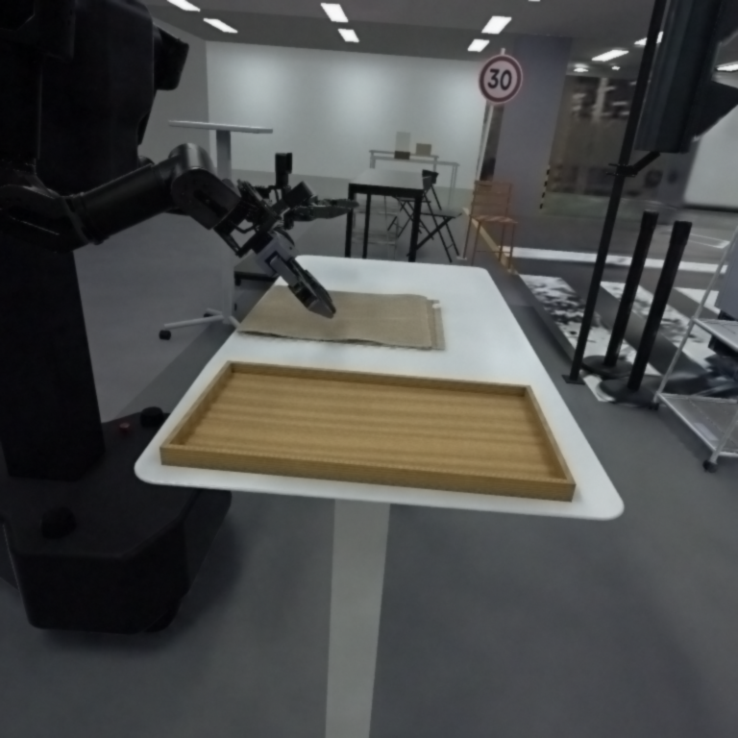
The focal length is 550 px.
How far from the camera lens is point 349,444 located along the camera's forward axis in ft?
2.294

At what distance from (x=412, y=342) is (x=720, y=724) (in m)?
1.118

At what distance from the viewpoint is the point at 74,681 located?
120.7 centimetres

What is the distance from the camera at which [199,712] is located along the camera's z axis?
1.166 m

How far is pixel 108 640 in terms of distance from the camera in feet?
4.289

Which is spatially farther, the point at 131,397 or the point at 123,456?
the point at 131,397

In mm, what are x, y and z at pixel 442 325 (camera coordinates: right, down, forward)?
(155, -92, 1153)

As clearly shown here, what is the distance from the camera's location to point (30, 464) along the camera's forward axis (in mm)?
1331

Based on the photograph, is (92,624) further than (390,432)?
Yes

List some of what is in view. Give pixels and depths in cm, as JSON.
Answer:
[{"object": "wooden tray wall", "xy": [528, 486], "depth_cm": 62.4}, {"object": "rack", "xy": [728, 429], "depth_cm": 213.8}, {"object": "brown towel", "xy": [398, 324], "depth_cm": 113.2}]

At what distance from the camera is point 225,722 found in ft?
3.778

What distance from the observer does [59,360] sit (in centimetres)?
123.2

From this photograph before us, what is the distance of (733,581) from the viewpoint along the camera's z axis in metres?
1.647

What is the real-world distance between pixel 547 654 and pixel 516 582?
23.5 cm

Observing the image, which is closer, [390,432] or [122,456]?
[390,432]

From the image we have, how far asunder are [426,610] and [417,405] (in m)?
0.882

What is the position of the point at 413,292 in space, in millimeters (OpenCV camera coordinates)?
(113, -194, 1391)

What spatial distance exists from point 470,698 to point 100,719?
2.607 feet
